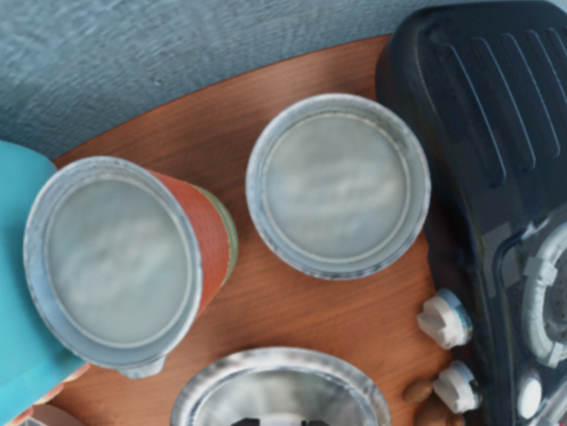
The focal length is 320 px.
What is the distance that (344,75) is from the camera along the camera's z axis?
0.168m

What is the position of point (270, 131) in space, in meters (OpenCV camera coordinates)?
(-0.005, -0.029, 0.111)

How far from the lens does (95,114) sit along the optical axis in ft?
0.503

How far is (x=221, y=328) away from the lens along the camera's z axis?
0.544 ft

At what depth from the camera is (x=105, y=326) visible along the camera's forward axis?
0.299ft

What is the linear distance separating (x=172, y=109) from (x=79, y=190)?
9.1 centimetres

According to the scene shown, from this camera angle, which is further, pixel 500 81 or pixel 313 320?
pixel 313 320

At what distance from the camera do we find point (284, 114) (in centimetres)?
11.1

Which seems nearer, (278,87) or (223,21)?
(223,21)

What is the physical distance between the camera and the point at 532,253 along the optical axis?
5.04 inches

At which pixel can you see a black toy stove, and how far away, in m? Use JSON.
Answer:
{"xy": [494, 99], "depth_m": 0.126}

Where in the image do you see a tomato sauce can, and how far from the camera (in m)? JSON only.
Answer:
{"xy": [134, 273], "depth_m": 0.090}

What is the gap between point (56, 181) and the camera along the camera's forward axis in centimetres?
8.4

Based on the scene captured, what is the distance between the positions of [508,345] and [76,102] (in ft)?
0.815

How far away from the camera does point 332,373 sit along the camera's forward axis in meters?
0.119

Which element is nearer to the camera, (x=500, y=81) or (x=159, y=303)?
(x=159, y=303)

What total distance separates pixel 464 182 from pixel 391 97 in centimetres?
5.5

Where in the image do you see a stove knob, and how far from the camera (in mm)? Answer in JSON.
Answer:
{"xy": [452, 391], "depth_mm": 146}

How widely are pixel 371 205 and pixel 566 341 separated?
151mm

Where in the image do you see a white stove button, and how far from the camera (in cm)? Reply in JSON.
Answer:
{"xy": [529, 408], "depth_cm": 12.5}

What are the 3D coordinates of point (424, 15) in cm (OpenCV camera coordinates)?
(6.8, -9.5, 12.6)
